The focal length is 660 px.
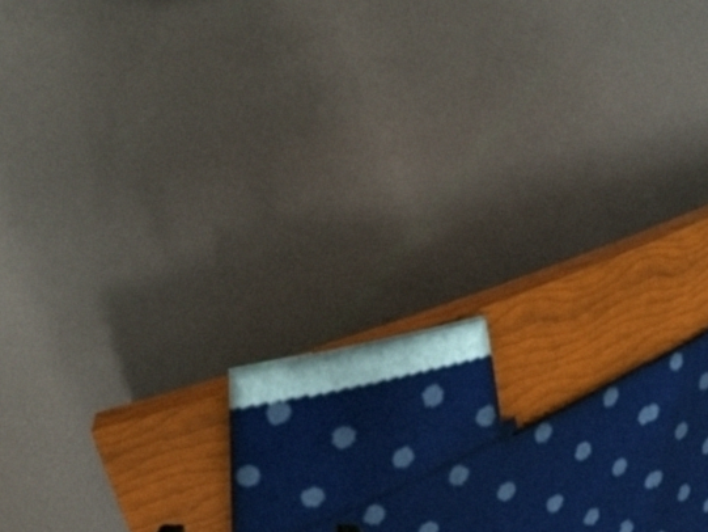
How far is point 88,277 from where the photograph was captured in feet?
0.877

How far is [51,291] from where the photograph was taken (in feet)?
0.863

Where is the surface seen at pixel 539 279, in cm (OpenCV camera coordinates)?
(7.6, 0.6, 26.1)

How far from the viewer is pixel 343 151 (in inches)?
11.64

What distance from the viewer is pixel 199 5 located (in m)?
0.269

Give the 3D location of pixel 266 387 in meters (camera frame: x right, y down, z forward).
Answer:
(-0.029, 0.041, 0.219)

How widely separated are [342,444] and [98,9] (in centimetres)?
20.7

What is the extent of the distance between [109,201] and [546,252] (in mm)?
217

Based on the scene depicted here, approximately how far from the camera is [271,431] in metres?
0.221

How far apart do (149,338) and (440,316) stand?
127 mm

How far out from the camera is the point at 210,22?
0.271 meters

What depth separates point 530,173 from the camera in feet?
1.071

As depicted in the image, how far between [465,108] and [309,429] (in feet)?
0.569

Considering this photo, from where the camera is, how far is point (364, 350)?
228 mm

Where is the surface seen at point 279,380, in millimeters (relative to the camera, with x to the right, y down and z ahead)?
(-25, 39, 220)

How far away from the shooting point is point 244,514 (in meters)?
0.222

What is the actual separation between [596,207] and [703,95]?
0.375 feet

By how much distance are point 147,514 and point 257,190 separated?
5.69 inches
